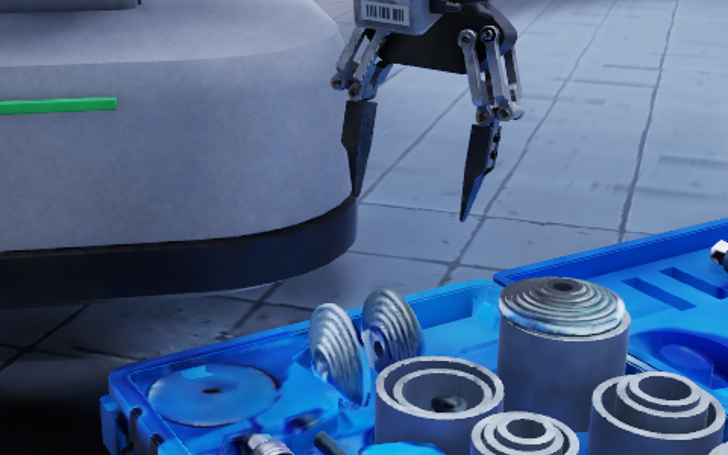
### Determine the distance from the stepped disc at pixel (599, 310) to the surface at (332, 179).
Measured in 3D, the distance from the stepped disc at pixel (599, 310) to the surface at (332, 179) is 0.289 m.

### Not the pixel distance, the real one: how far is the surface at (534, 364) from the press sleeve at pixel (489, 442)?
The estimated distance from the press sleeve at pixel (489, 442) to the surface at (534, 364) is 0.110 m.

### what depth is the surface at (108, 112) at
The z-distance from the camera to the surface at (108, 112) is 0.814 m.

### Find the depth of the press sleeve at pixel (489, 442).
In this image, the depth of the press sleeve at pixel (489, 442) is roughly 0.630 m.

### Quick one: depth of the stepped disc at pixel (599, 310)?
The depth at the stepped disc at pixel (599, 310) is 0.730 m.

### How much further from the camera does the surface at (332, 179) appear to be than the surface at (467, 384)?
Measured from the camera, the surface at (332, 179) sits behind the surface at (467, 384) by 0.196 m.

### How far away from the viewer does the surface at (534, 364) sit?
The photo places the surface at (534, 364) at a depth of 0.727 m.

### Is the surface at (524, 269) farther from the camera than the surface at (49, 135), or is it the other way around?
Between the surface at (49, 135) and the surface at (524, 269), the one that lies farther from the camera is the surface at (524, 269).

